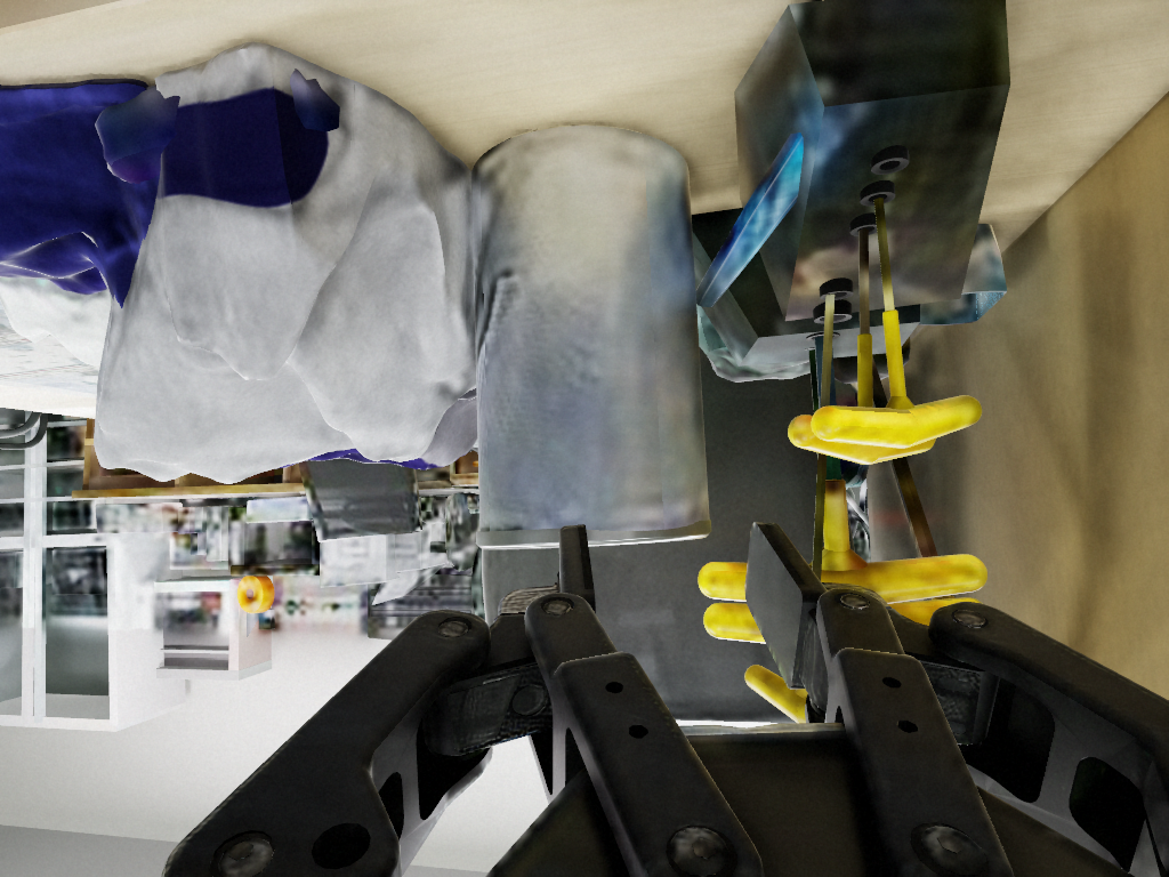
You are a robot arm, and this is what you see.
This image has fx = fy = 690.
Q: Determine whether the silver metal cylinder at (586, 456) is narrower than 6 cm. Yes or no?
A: no
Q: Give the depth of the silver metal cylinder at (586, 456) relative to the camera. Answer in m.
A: It's about 0.243 m away.
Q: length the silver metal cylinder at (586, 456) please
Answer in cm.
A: Probably 15.3 cm.
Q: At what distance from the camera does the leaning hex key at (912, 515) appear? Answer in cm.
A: 38.3 cm from the camera.
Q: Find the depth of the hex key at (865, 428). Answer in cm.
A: Maybe 21.9 cm.
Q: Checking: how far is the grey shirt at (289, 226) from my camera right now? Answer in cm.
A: About 20.8 cm from the camera.
